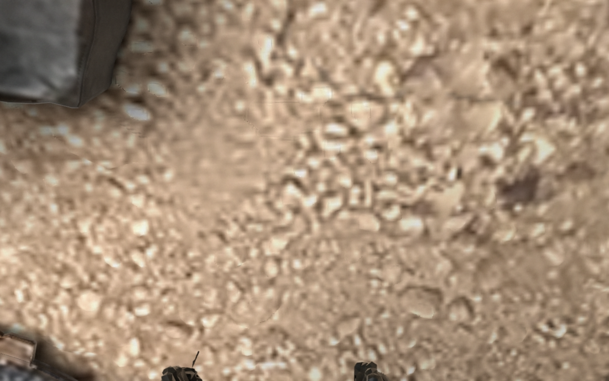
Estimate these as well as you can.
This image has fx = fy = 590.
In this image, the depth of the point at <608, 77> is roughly 12.9 cm.
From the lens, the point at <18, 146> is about 13.2 cm away.
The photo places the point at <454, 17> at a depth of 12.5 cm.
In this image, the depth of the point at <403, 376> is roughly 15.3 cm.
